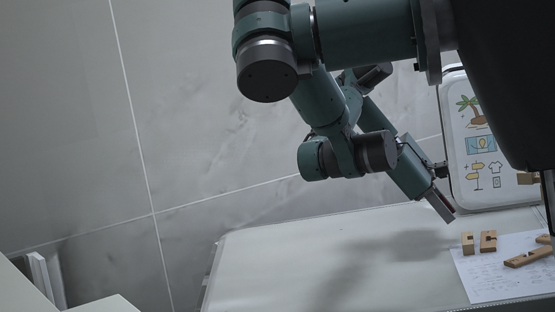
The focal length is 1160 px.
Going straight from point column 243, row 284 to the flat notched wood board at pixel column 543, row 252 covers fifty-one centimetres.
Going straight from point column 181, row 104 to point column 215, row 21 covers eighteen centimetres.
Point column 181, row 104 appears at a camera distance of two hundred twenty-six centimetres.
A string stretched from point column 454, row 39 to point column 539, row 228 would measure seventy-six centimetres.
Between point column 77, row 152 and point column 42, row 80, the distance is fifteen centimetres.
As far as I can tell, point column 77, row 152 is two hundred nineteen centimetres from the camera.
